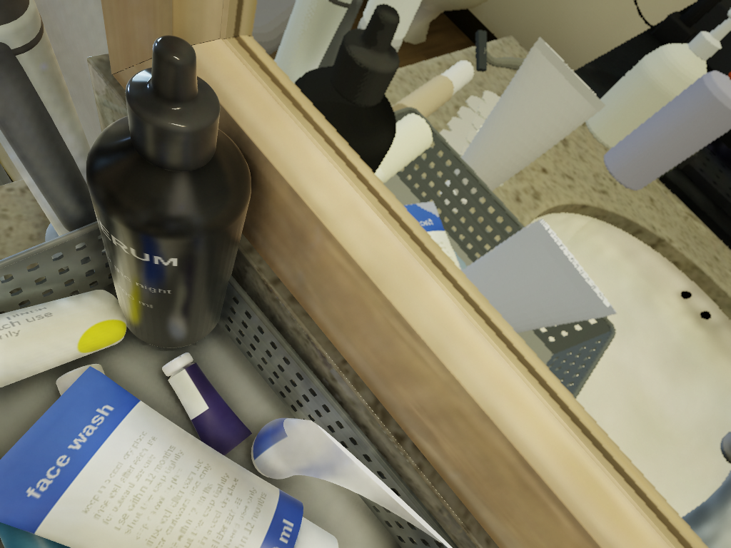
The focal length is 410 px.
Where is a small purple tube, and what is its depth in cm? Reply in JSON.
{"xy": [204, 412], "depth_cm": 21.5}
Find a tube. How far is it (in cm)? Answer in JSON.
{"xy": [317, 459], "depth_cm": 13.9}
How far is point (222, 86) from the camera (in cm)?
15.2
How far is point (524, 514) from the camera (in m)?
0.146
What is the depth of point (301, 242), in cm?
16.1
